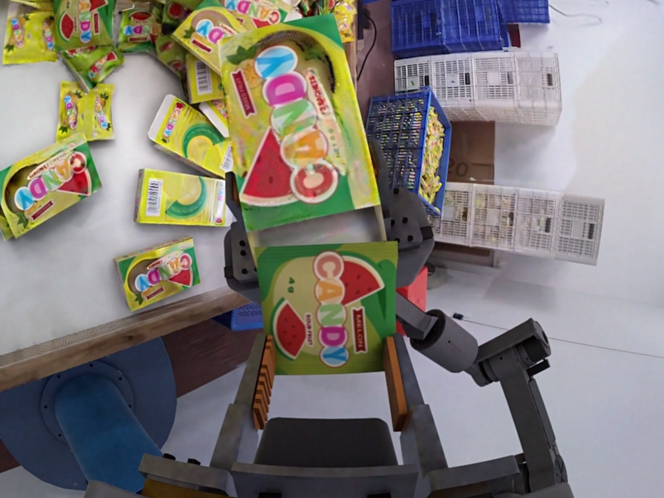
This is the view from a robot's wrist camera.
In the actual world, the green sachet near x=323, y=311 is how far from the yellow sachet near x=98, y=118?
0.29 metres
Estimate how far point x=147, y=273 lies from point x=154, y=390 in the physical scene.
0.60 metres
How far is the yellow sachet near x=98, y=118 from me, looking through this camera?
0.24 metres
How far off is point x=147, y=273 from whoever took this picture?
0.30 metres
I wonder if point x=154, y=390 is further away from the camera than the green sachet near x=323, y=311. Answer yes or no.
yes
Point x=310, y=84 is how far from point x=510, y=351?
0.49 metres
